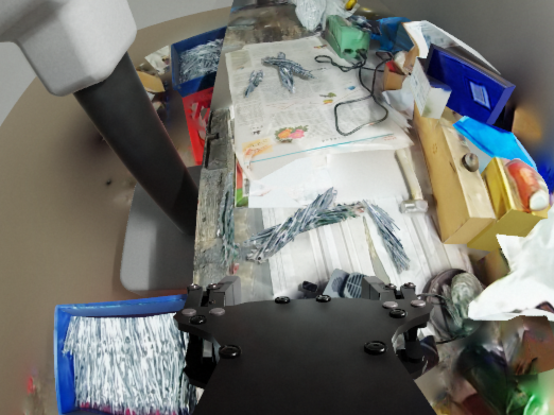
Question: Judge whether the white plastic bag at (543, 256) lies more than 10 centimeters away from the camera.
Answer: Yes

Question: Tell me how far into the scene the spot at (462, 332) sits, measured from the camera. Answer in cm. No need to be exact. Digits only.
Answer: 31

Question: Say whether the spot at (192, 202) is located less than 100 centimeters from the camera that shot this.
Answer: Yes

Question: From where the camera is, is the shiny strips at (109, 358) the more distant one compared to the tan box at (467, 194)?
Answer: Yes

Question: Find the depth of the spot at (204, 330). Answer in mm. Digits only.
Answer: 75

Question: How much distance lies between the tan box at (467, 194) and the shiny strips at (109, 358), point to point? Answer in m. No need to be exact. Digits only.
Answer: 0.76

